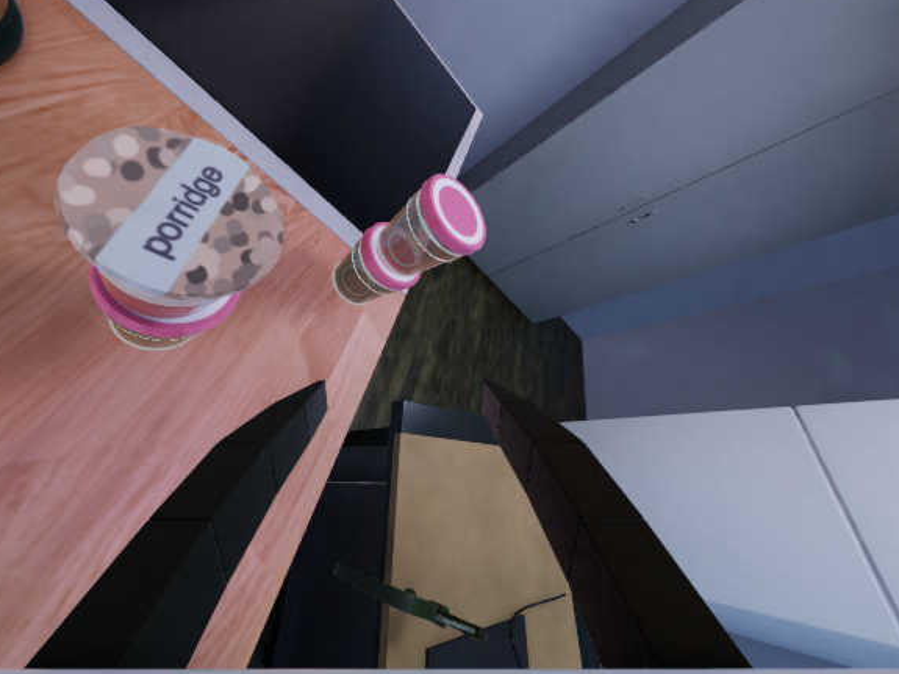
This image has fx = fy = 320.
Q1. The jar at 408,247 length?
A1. 11.3 cm.

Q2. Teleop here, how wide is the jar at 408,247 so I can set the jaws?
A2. 6.9 cm.

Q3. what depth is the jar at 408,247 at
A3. 31.0 cm.

